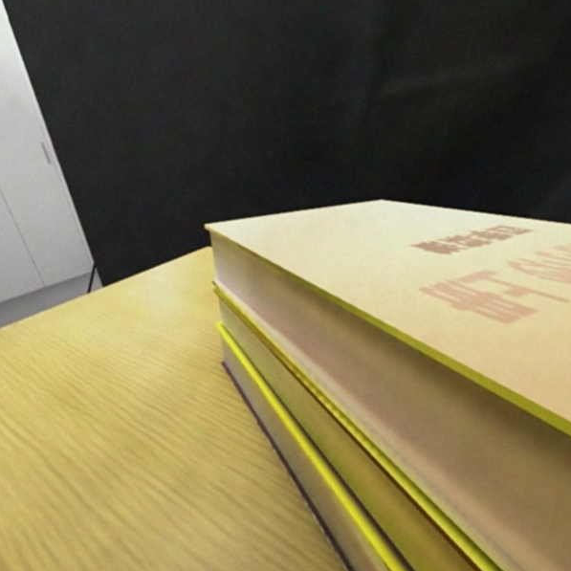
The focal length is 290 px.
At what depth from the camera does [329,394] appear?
0.108m

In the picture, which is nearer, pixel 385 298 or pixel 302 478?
pixel 385 298

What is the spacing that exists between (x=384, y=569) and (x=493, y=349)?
0.298 ft

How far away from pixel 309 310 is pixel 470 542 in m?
0.080

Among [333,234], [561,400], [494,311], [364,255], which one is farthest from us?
[333,234]

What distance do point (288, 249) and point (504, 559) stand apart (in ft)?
0.410

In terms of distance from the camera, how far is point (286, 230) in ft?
0.604

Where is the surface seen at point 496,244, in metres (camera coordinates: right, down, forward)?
(0.096, -0.015, 0.148)

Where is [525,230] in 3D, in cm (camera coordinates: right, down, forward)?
(12.5, -2.5, 17.3)

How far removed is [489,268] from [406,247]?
36 millimetres

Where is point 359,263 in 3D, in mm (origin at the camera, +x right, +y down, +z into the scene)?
(29, -6, 125)

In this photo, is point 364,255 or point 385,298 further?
point 364,255

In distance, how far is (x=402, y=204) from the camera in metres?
0.263

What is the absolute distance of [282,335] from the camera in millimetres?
138

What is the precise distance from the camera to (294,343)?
0.130 metres

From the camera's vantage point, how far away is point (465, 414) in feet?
0.217

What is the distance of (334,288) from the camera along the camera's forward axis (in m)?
0.101

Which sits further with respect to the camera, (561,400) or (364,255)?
(364,255)

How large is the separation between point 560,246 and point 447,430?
12.0cm

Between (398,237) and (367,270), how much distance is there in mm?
56

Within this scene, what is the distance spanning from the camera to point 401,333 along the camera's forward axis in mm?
75

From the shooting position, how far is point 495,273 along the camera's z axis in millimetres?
113

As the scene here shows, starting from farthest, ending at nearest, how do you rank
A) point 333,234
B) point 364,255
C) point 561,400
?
1. point 333,234
2. point 364,255
3. point 561,400
